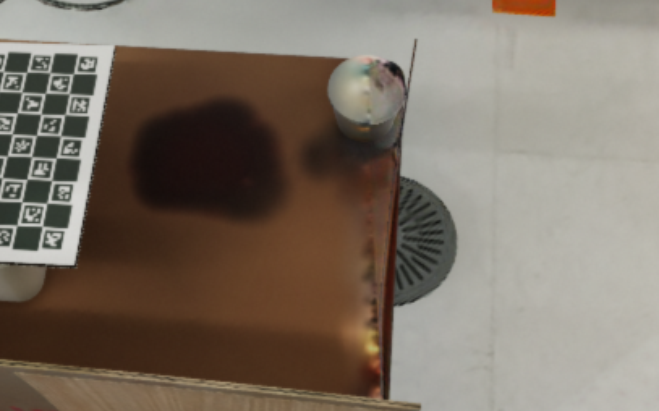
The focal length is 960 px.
Given 50 cm, is the white tub at (2, 288) nearer the camera than that? (Y/N)

N

In this picture, how far from the camera is the cup at (369, 104), in centimeters?

approx. 85.6 cm

ok so point (5, 146) and point (12, 392), which one is further away from the camera in this shot

point (5, 146)

What's the z-distance of the calibration board at (7, 138) from the camera, in centimeters?

approx. 74.7 cm

From the camera, how far is point (18, 363), in centimeters?

approx. 51.4 cm

Compute the depth of point (102, 75) in camera coordinates. In centimeters, please.

approx. 77.4 cm

How far from the camera would you say point (25, 59) is, in centimeters?

approx. 78.1 cm

What is the depth value of point (44, 104), in centimeters?

approx. 76.1 cm

